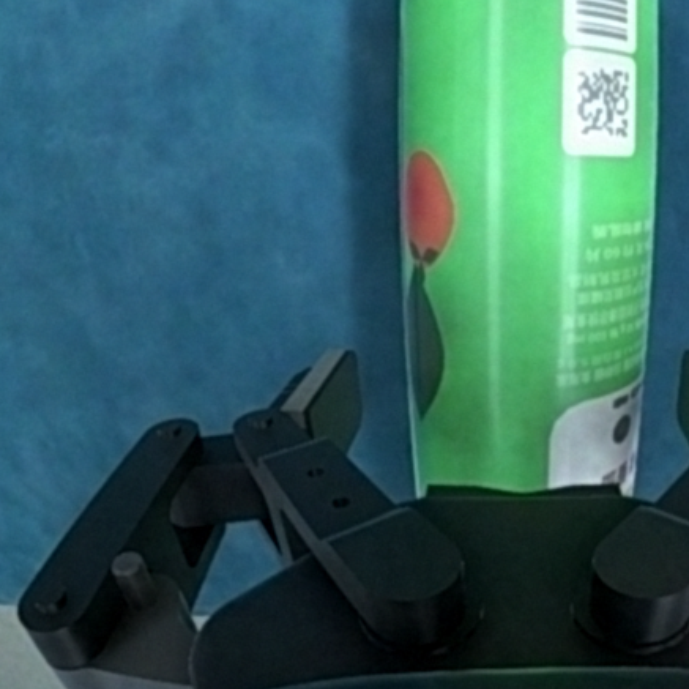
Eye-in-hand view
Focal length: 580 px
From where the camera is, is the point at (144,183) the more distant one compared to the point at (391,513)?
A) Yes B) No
A
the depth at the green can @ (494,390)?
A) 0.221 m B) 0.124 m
B
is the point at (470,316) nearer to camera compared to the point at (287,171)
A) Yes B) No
A
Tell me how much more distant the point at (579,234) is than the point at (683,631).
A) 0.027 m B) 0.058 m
B
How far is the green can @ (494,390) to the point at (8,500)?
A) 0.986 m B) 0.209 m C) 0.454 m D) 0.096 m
B
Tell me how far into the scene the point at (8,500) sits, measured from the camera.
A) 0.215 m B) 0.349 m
A
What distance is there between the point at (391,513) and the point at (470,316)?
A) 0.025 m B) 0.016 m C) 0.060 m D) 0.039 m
C
